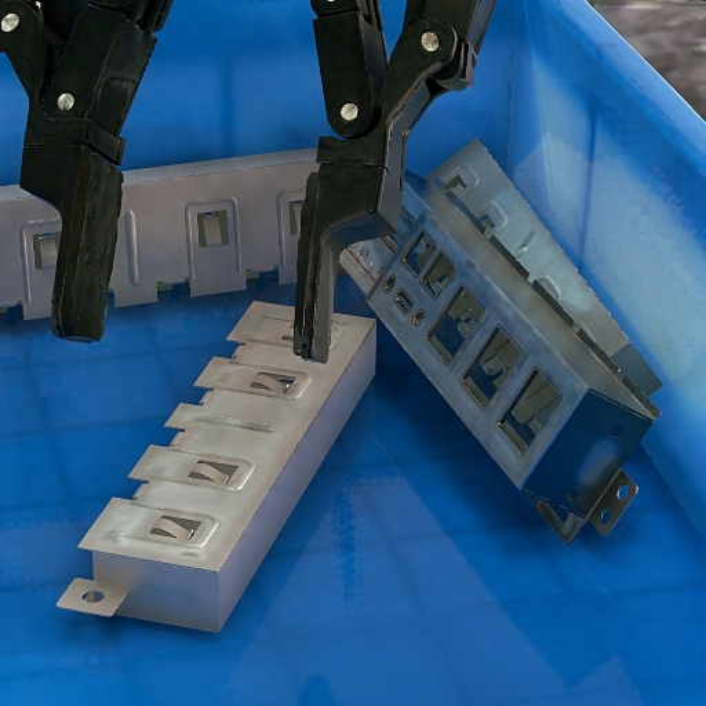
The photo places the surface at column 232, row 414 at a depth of 61.1 centimetres.
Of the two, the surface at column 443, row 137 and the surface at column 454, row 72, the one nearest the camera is the surface at column 454, row 72.
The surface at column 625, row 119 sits 63.4 centimetres from the camera.
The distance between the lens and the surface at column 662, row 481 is 61.8 centimetres.
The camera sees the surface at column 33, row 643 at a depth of 55.9 centimetres.
